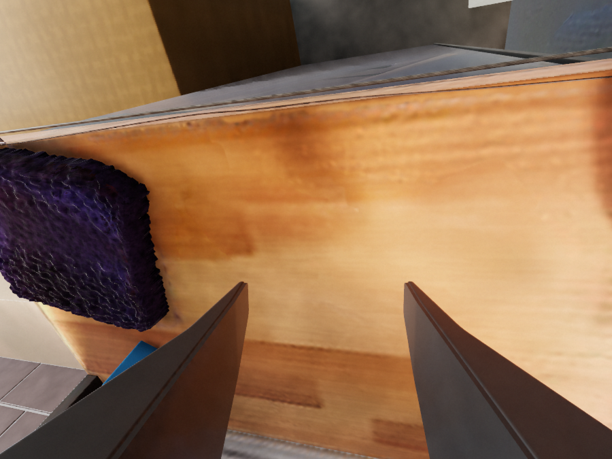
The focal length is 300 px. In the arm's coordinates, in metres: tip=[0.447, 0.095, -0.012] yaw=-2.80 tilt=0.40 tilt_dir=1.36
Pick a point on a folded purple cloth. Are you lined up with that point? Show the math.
Folded purple cloth: pixel (58, 216)
Spot straight below the gripper: (343, 239)
Gap right in the picture ≈ -0.143 m
Gap up in the picture ≈ 0.001 m
Picture right, in the arm's axes = (cos(yaw), sin(yaw)) = (cos(-2.80), sin(-2.80)) = (-0.942, -0.335)
Picture up, in the arm's axes = (-sin(yaw), cos(yaw)) = (0.335, -0.942)
Move = gap right × picture right + gap up × picture up = -0.143 × (-0.942, -0.335) + 0.001 × (0.335, -0.942) = (0.135, 0.047) m
New position = tip + move = (0.447, 0.095) + (0.135, 0.047) = (0.582, 0.142) m
Distance to move = √(0.135² + 0.047²) = 0.143 m
Lined up (within 0.02 m)? 0.143 ≥ 0.02, so no
